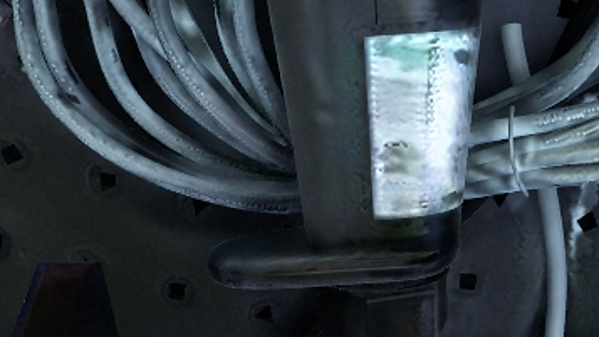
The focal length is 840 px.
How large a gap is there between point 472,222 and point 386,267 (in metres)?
0.06

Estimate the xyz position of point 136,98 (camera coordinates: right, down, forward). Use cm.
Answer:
(-3.9, -1.7, 20.4)

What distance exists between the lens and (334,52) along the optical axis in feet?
0.54

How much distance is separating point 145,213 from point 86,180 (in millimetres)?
18

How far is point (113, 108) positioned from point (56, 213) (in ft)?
0.11

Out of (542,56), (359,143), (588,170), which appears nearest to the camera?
(359,143)

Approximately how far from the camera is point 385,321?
0.18m

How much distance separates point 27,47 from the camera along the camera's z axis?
19.8cm

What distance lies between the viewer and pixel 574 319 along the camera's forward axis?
229mm

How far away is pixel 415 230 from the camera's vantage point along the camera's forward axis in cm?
17.3

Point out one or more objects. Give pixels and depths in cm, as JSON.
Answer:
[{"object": "handheld controller", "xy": [343, 74], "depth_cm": 16.4}]

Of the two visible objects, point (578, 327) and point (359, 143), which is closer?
point (359, 143)

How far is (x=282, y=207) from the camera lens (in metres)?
0.20

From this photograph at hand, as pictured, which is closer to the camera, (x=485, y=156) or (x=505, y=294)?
(x=485, y=156)

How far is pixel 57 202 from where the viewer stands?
0.23 m

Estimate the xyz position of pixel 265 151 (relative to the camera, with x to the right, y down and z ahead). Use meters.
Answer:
(-0.008, -0.004, 0.197)

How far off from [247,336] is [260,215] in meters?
0.04

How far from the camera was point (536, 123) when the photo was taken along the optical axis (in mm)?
188
